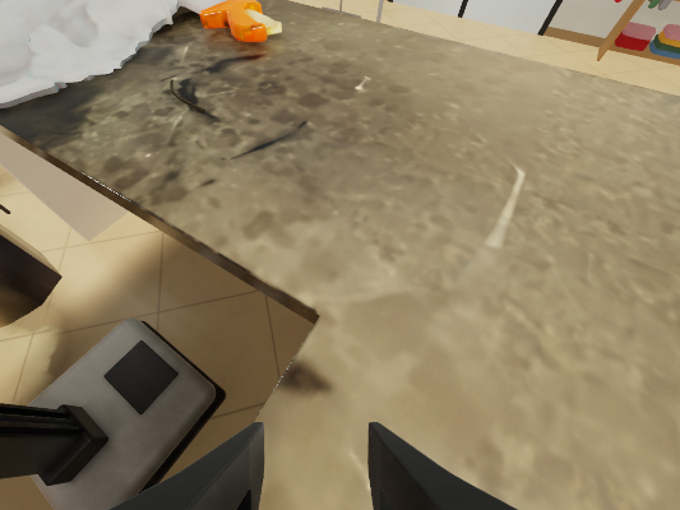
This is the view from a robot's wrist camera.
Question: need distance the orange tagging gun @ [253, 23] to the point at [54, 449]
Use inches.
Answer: 42.0

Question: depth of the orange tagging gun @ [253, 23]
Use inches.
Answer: 16.5

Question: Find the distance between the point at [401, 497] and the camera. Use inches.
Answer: 1.9

